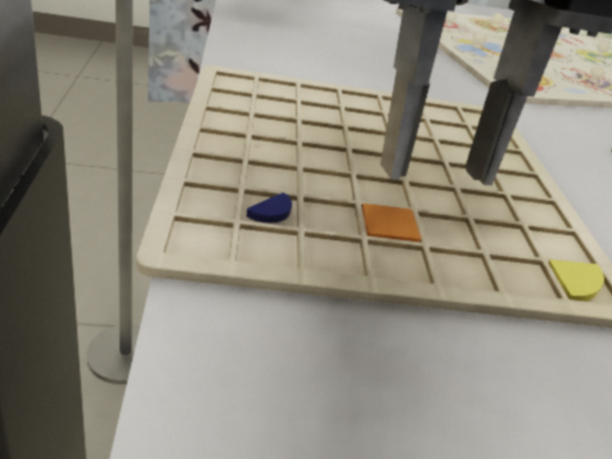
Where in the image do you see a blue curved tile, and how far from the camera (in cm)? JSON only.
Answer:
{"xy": [261, 212], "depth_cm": 27.6}

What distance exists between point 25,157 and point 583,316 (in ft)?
0.920

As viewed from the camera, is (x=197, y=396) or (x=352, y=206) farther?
(x=352, y=206)

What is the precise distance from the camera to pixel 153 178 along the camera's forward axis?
166.1 cm

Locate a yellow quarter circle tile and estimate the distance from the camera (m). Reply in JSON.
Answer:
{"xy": [583, 287], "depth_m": 0.270}

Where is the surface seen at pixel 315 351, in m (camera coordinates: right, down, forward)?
(0.004, 0.045, 0.223)

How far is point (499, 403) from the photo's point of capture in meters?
0.217

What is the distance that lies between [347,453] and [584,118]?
0.385 metres

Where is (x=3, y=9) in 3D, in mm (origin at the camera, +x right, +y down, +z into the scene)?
(-133, -97, 260)

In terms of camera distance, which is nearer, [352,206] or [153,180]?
[352,206]

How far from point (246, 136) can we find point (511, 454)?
0.703 feet

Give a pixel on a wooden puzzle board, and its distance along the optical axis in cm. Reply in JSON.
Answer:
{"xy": [580, 93], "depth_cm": 50.4}

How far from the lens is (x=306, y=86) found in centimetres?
41.8

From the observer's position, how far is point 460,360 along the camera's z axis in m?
0.232

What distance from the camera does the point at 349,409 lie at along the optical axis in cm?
20.4

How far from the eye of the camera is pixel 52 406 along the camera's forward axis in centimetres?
38.6

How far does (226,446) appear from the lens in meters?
0.185

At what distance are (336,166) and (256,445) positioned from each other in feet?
0.595

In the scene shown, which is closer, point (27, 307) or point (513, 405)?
point (513, 405)

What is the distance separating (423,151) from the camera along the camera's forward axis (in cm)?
36.8
